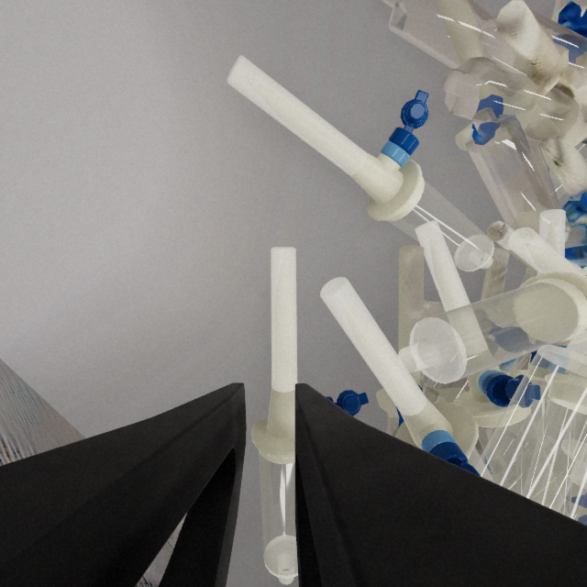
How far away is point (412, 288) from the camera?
0.318 ft

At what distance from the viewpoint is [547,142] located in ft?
0.364

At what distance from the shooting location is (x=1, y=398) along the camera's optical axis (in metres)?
0.063

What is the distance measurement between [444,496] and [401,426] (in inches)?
2.99

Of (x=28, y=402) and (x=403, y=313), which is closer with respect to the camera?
(x=28, y=402)

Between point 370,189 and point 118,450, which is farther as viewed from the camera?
point 370,189

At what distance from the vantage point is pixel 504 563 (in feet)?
0.057

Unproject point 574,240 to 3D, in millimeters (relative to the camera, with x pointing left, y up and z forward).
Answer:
(-92, 17, 117)

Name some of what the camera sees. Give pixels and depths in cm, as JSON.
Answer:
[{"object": "drip chamber", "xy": [453, 341], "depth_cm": 6.4}]

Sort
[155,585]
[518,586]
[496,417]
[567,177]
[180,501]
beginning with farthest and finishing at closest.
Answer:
[567,177] > [496,417] > [155,585] > [180,501] > [518,586]

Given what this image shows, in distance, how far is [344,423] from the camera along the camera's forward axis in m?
0.044

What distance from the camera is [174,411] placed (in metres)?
0.050

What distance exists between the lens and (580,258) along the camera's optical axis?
12.6cm

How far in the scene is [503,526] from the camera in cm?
2.0

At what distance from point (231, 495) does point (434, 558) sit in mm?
54

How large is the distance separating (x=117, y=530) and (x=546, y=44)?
0.415 feet

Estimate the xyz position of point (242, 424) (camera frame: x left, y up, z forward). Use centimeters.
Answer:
(1.1, -2.8, 7.6)
